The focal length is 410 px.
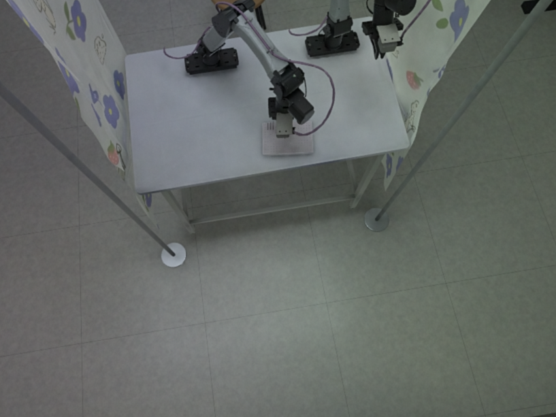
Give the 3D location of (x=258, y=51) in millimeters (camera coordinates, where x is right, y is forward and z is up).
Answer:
(-55, 1143, 431)

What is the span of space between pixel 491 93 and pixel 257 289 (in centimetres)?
174.0

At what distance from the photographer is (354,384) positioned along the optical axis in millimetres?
1905

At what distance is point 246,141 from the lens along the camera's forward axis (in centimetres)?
148.5

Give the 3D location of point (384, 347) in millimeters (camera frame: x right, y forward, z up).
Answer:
(501, 1961, -657)

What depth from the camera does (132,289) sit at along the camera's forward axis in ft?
6.686

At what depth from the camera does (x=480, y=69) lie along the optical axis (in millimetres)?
2480

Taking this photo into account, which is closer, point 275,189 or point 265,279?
point 265,279

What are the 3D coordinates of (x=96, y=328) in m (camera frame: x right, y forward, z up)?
(-0.881, 1.973, -0.587)

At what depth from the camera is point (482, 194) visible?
2219mm

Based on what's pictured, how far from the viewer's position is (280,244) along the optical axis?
212.1 cm

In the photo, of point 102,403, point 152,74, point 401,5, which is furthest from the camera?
point 102,403

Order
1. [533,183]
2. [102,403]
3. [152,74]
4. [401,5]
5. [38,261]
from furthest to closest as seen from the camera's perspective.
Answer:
[533,183], [38,261], [102,403], [152,74], [401,5]

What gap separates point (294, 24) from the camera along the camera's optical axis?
101.70 inches

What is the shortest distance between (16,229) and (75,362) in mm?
776

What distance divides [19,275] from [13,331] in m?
0.275

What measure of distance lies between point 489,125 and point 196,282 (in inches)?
71.64

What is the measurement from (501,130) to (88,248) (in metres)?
2.323

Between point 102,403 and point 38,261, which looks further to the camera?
point 38,261

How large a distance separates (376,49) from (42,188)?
188.9 centimetres

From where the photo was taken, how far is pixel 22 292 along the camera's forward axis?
79.79 inches

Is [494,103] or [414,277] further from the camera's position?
[494,103]

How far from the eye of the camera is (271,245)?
2118 millimetres
